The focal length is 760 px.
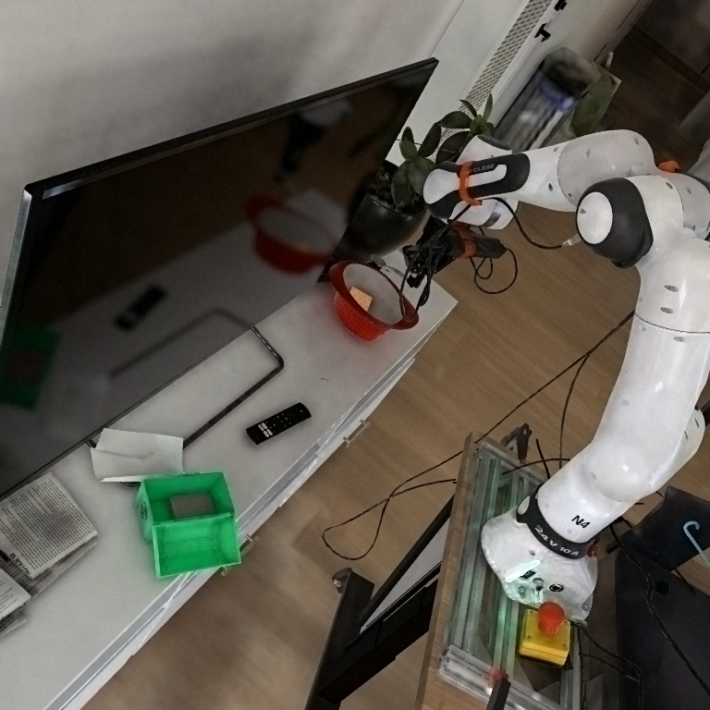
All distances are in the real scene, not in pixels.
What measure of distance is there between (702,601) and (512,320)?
199.0cm

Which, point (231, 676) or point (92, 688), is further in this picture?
point (231, 676)

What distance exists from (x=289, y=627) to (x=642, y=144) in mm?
1398

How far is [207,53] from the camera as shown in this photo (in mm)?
1175

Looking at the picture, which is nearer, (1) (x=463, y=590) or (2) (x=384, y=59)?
(1) (x=463, y=590)

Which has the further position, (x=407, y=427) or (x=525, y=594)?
(x=407, y=427)

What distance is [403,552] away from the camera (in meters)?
2.217

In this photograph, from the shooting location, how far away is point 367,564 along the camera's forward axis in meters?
2.128

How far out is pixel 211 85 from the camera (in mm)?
1256

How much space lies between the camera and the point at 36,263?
756 millimetres

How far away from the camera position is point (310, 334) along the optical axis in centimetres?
169.3

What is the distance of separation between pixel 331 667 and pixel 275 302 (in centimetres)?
84.4

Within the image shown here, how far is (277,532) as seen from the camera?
2057 millimetres

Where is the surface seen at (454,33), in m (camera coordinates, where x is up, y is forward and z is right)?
(0.910, 2.149, 0.281)

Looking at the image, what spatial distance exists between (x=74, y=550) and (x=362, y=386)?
73.2 centimetres

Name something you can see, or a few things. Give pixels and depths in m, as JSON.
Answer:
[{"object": "green box", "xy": [201, 534], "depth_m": 1.225}, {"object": "black television", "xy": [72, 325], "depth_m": 0.909}, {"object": "black remote control", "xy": [261, 434], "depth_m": 1.416}, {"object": "printed paper", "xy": [13, 570], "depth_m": 1.051}, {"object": "red bowl", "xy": [385, 299], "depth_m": 1.822}]

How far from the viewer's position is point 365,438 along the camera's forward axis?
244.3cm

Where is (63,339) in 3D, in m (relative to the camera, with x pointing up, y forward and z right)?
(0.018, 0.913, -0.351)
